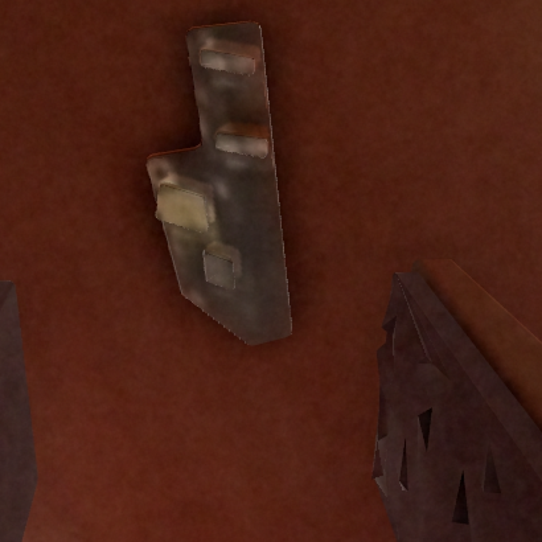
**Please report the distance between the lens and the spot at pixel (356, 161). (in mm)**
113 mm

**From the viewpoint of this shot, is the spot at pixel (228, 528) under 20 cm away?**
yes

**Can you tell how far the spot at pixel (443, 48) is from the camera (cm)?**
11.0 cm

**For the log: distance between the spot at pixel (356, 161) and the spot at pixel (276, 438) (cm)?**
4.3 cm

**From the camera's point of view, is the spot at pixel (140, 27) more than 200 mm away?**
no

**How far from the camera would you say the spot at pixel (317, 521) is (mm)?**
132 mm

